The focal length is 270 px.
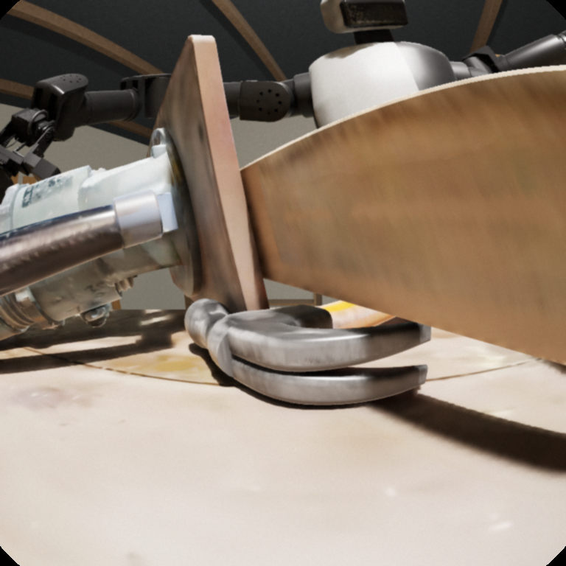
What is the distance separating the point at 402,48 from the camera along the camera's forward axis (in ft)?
1.008

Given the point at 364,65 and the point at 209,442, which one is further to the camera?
the point at 364,65

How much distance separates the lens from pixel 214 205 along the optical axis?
0.421ft

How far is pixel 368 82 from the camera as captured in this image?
33.3cm

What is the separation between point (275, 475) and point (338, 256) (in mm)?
70

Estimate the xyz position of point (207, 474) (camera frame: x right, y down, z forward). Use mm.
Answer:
(-19, 49, 53)

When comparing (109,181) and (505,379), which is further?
(109,181)

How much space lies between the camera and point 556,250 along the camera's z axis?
0.103 ft

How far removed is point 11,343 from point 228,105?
573mm

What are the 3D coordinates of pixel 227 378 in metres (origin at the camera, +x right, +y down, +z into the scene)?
(-0.025, 0.044, 0.115)

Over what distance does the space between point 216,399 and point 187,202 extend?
0.403ft

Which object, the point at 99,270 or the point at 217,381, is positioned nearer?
the point at 217,381

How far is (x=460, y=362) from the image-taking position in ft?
0.340

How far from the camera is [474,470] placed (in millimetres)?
41

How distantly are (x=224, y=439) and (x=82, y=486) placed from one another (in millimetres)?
45

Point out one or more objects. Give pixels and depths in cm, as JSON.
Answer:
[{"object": "hammer", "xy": [241, 346], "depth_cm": 9.5}]

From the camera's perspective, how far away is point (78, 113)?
1.068 feet

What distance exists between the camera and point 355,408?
3.25 inches
